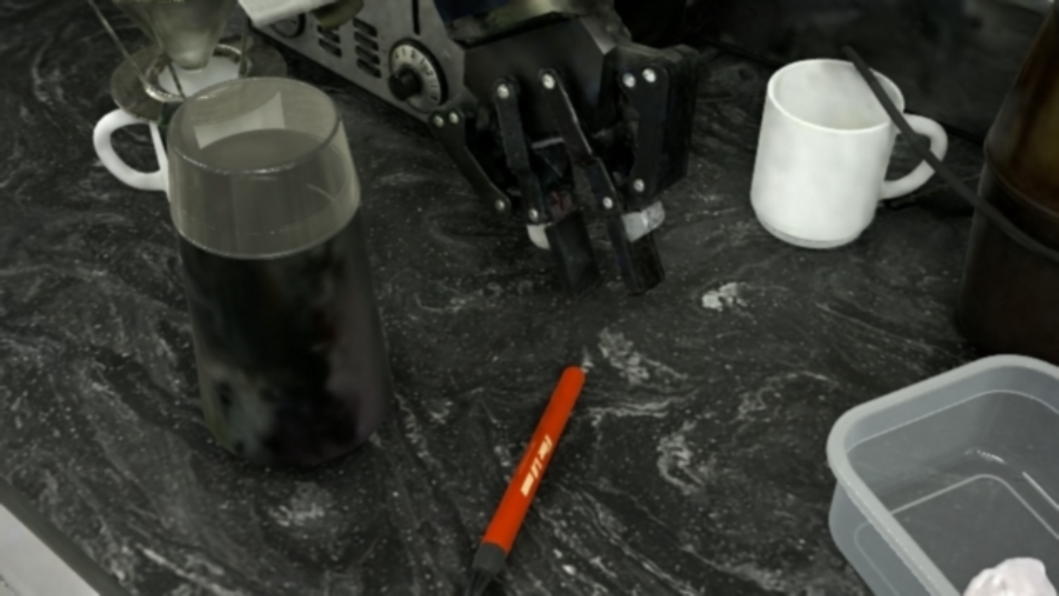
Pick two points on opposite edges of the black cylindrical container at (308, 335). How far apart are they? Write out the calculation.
Actual size ≈ 9.0 cm
Edge pixels: (194, 353), (381, 324)
Size in pixels = √((381 − 194)² + (353 − 324)²) = 189 px
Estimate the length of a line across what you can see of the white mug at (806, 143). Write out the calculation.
Actual size ≈ 10.6 cm
Edge pixels: (766, 90), (868, 225)
Size in pixels = √((868 − 766)² + (225 − 90)²) = 169 px
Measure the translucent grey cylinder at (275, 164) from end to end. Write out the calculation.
Actual size ≈ 7.8 cm
Edge pixels: (168, 180), (351, 154)
Size in pixels = √((351 − 168)² + (180 − 154)²) = 185 px
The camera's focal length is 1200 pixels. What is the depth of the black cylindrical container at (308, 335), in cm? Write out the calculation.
Depth = focal length × actual size ÷ size in pixels = 1200 × 9.0 ÷ 189 = 57.1 cm
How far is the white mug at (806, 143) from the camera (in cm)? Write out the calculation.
Depth = focal length × actual size ÷ size in pixels = 1200 × 10.6 ÷ 169 = 75.3 cm
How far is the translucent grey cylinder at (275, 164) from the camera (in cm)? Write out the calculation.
Depth = focal length × actual size ÷ size in pixels = 1200 × 7.8 ÷ 185 = 50.6 cm
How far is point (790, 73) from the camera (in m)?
0.72
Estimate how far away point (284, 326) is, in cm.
53.9
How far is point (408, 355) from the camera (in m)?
0.66
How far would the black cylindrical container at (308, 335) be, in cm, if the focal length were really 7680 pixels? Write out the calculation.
Depth = focal length × actual size ÷ size in pixels = 7680 × 9.0 ÷ 189 = 365.7 cm
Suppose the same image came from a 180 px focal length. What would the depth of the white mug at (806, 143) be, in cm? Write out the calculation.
Depth = focal length × actual size ÷ size in pixels = 180 × 10.6 ÷ 169 = 11.3 cm
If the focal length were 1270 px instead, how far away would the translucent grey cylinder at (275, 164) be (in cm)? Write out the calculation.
Depth = focal length × actual size ÷ size in pixels = 1270 × 7.8 ÷ 185 = 53.5 cm
